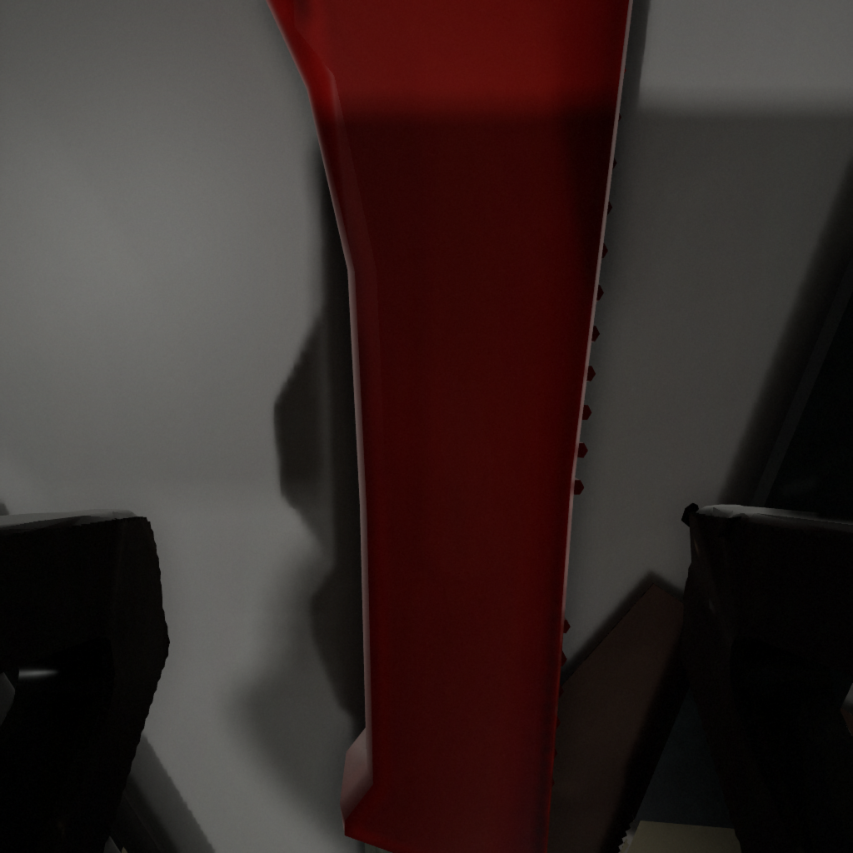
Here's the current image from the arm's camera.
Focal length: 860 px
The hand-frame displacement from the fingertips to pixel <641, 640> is 28 mm to the right, 24 mm down and 29 mm forward.
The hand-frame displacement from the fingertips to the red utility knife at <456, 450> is 3 mm to the right, 7 mm up and 14 mm forward.
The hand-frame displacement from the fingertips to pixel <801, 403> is 43 mm to the right, 9 mm up and 26 mm forward.
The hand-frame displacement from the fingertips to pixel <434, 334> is 1 mm to the right, 19 mm up and 14 mm forward.
